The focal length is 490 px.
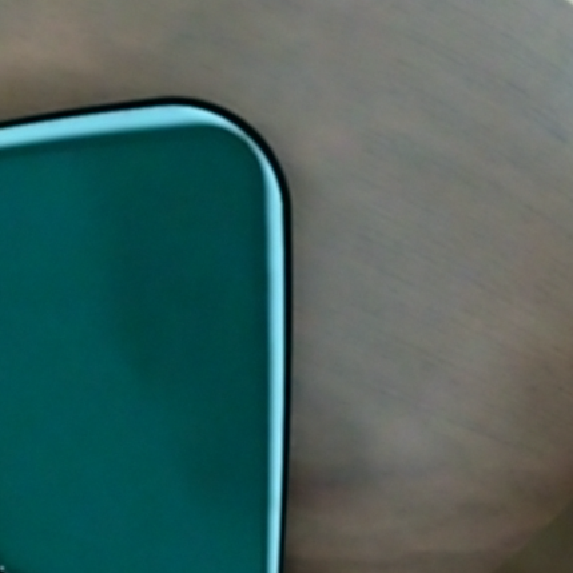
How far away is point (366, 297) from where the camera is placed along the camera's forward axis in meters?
0.156

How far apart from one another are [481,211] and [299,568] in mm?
185

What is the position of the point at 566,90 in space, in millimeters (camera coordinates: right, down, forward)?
(87, -58, 125)

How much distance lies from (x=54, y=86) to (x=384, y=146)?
103 millimetres

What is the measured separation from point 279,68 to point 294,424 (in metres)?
0.123

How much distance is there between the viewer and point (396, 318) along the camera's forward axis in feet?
0.519

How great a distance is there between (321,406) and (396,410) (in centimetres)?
2.8

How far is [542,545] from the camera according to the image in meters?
0.191

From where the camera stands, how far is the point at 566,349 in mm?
159

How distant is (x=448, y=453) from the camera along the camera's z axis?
0.591 feet

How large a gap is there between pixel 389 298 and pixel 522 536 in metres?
0.151

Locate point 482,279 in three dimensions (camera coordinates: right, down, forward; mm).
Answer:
(64, -2, 151)

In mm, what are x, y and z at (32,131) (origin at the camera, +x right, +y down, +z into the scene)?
(-63, -40, 107)

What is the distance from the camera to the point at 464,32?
0.121 metres

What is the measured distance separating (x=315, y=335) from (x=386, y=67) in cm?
8.7

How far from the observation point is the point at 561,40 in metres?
0.119

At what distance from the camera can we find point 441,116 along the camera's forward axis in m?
0.132

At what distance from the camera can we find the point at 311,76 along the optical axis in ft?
0.425
